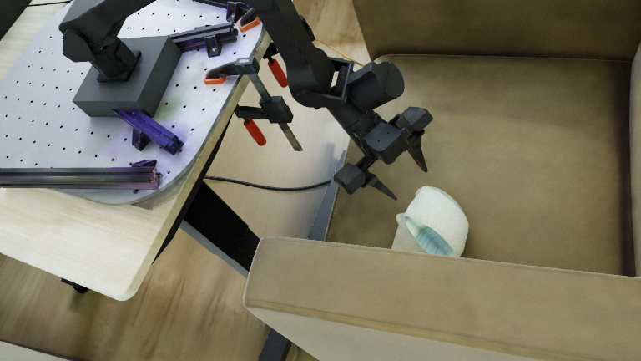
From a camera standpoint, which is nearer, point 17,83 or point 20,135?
point 20,135

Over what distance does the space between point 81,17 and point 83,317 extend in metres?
1.20

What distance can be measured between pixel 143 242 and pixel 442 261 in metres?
0.42

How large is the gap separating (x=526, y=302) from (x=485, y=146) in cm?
43.3

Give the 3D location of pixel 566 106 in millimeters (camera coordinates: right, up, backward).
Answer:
(460, 138, -959)

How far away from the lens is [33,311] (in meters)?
1.71

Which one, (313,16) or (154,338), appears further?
(313,16)

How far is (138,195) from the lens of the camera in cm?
77.5

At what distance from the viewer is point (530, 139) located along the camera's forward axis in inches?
36.93

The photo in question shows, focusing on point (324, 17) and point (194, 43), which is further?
point (324, 17)

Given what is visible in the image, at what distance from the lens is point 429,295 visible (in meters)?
0.61

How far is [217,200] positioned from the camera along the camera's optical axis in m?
0.93

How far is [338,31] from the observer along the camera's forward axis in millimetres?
1919

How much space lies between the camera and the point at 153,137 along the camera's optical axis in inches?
31.17

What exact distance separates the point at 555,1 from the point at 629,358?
0.67 m

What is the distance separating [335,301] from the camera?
2.121 feet

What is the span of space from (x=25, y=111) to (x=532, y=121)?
957mm

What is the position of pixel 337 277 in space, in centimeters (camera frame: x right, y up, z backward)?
(2.2, -12.5, -66.1)

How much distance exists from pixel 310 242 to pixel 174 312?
988 mm

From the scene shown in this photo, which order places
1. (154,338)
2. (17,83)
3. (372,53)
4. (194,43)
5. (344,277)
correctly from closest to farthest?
(344,277), (194,43), (17,83), (372,53), (154,338)

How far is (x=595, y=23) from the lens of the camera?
96.0 cm

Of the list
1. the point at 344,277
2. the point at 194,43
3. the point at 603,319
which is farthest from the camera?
the point at 194,43

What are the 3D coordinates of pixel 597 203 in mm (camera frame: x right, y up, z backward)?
(464, -38, -859)
